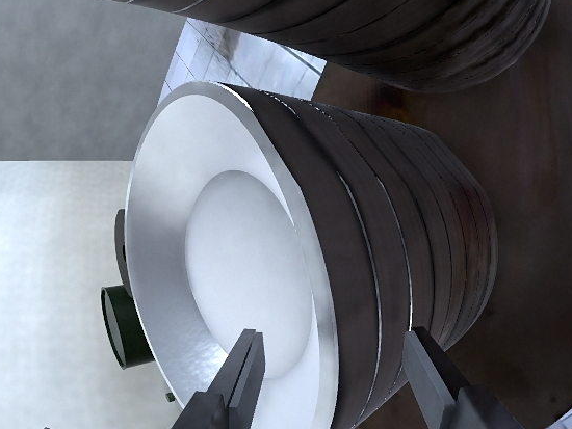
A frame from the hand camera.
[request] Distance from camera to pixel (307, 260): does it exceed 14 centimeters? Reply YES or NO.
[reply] NO
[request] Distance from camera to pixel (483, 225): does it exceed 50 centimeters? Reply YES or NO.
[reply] NO
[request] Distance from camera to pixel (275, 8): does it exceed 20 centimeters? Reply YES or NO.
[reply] NO
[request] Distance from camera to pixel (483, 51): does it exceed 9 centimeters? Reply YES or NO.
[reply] YES
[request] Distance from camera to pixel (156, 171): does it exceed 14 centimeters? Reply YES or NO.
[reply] YES
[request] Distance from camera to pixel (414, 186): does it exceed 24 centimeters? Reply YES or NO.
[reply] NO
